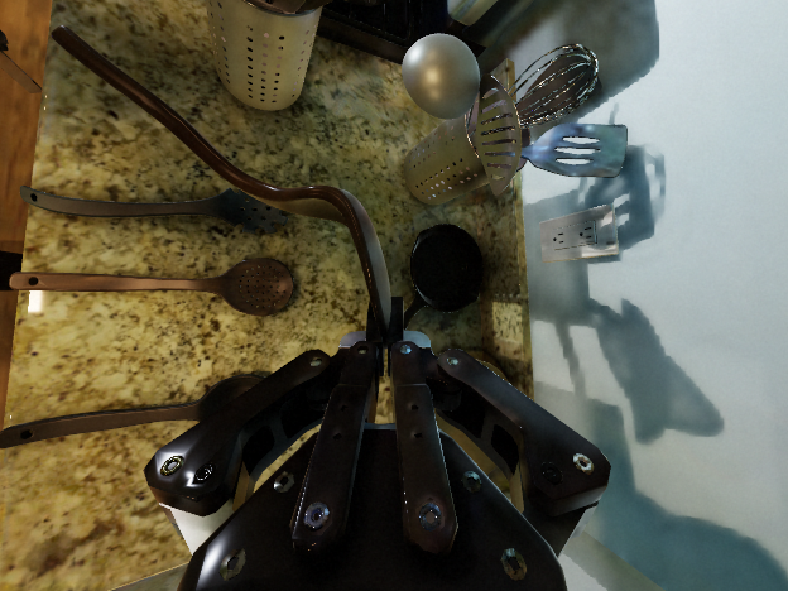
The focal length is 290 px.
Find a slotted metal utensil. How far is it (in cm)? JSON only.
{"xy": [499, 187], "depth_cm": 32.8}
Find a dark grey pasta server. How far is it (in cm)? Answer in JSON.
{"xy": [225, 203], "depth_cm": 38.9}
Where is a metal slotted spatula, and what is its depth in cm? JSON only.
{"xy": [609, 143], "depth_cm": 36.9}
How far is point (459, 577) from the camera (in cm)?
6.2
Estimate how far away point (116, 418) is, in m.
0.327
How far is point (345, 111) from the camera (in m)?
0.498
